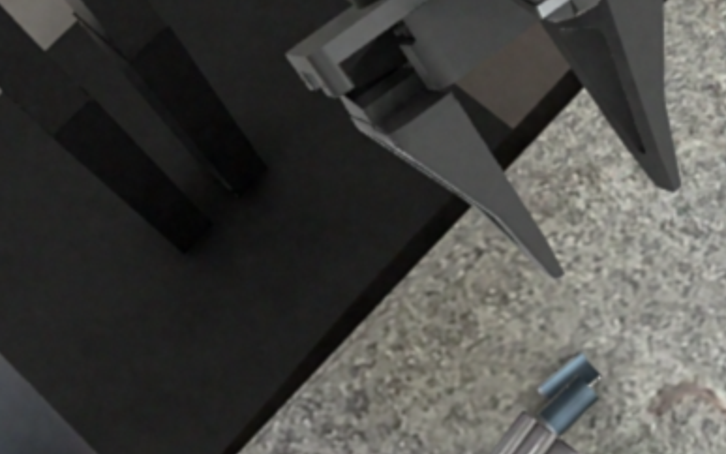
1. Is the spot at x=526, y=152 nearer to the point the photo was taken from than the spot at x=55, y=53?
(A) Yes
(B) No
A
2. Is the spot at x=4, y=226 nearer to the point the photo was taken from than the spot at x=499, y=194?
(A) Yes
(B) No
B
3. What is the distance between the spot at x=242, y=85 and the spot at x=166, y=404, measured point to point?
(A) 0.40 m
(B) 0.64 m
A
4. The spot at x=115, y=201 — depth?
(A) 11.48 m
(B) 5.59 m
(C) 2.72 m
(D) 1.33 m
D
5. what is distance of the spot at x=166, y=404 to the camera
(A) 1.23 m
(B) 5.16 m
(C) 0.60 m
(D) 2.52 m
A
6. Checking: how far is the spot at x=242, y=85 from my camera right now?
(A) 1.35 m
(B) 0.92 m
A
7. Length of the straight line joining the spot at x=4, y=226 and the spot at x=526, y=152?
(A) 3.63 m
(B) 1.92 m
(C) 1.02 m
C
